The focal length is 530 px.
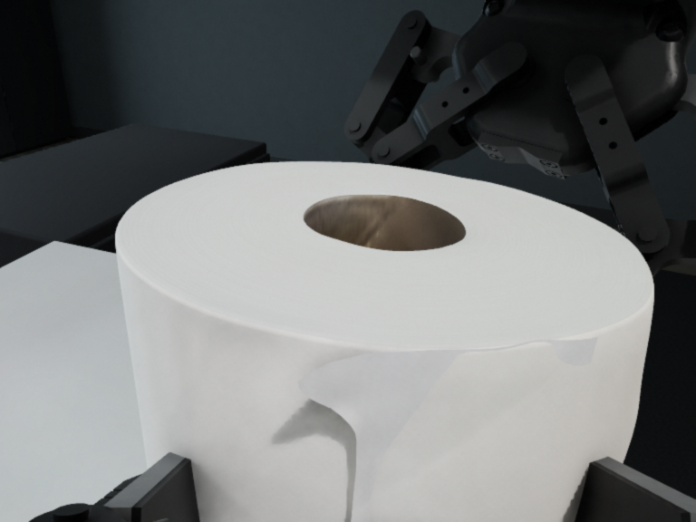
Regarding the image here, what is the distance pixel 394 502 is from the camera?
0.325 feet

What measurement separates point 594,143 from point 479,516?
0.409 feet

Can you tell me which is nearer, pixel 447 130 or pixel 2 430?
pixel 447 130

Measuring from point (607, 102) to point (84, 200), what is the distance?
1189 mm

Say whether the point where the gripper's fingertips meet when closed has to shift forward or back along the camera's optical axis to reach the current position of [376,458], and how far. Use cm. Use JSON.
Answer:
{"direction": "back", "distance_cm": 3.3}

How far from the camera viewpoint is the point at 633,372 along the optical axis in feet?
0.37

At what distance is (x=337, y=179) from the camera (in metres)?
0.18

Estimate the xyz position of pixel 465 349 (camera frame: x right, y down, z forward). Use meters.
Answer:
(0.020, 0.015, 0.091)

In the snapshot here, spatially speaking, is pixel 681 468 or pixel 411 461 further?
pixel 681 468

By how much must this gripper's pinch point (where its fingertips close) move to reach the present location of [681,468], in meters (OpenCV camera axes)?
(0.911, 0.516, 1.321)

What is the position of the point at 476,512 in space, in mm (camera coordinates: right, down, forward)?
(25, 49, 102)

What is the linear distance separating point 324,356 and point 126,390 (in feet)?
1.71

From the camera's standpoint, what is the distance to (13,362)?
0.58 m

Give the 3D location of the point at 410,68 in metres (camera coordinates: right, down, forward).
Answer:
(0.027, -0.082, 0.223)

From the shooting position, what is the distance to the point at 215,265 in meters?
0.11

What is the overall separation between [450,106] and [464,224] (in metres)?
0.07

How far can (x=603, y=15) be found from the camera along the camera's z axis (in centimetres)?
18.1

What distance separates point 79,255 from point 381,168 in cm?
74.0

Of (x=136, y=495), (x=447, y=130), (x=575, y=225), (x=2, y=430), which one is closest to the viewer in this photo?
(x=136, y=495)

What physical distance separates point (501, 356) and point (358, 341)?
0.084ft

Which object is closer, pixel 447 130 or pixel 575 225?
pixel 575 225

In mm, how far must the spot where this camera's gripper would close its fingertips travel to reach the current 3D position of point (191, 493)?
45

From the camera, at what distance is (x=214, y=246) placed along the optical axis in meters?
0.12

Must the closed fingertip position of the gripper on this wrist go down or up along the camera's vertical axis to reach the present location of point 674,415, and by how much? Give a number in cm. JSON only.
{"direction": "down", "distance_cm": 42.6}

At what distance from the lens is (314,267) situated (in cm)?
11.5

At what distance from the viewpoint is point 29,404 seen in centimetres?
52.1

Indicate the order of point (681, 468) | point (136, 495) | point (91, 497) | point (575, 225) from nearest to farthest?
1. point (136, 495)
2. point (575, 225)
3. point (91, 497)
4. point (681, 468)
